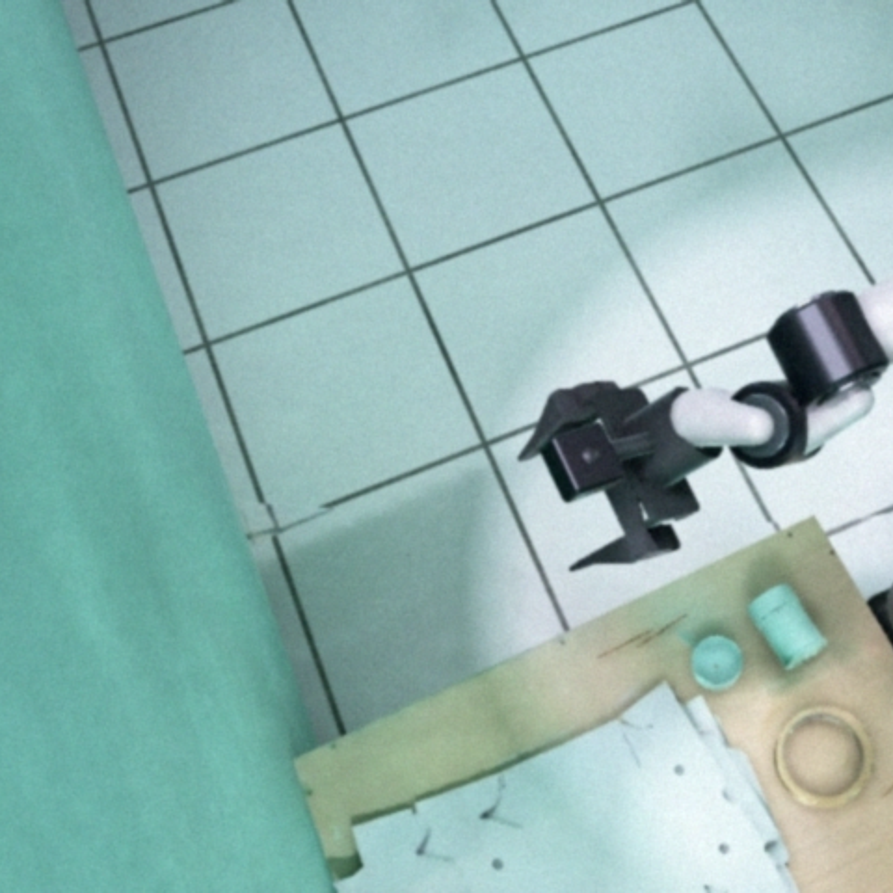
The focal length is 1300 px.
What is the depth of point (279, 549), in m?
1.632
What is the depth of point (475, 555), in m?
1.626
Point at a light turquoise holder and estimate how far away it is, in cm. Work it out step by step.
Pixel: (789, 624)
Opposite edges: (764, 592), (808, 658)
Size in pixels = sqrt((808 - 764)^2 + (658 - 592)^2) = 79 px
Real size ≈ 7.7 cm
Distance = focal length * real size / size in pixels = 1300 * 7.7 / 79 = 126.7 cm
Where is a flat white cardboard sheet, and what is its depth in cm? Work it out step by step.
Pixel: (717, 752)
Opposite edges: (703, 735), (769, 842)
Size in pixels = sqrt((769 - 703)^2 + (842 - 735)^2) = 126 px
Real size ≈ 11.2 cm
Distance = focal length * real size / size in pixels = 1300 * 11.2 / 126 = 115.6 cm
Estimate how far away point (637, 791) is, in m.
1.198
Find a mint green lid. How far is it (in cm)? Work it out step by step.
Pixel: (707, 657)
Opposite edges: (692, 663), (742, 663)
Size in pixels = 742 - 692 = 50 px
Real size ≈ 4.9 cm
Distance = focal length * real size / size in pixels = 1300 * 4.9 / 50 = 127.4 cm
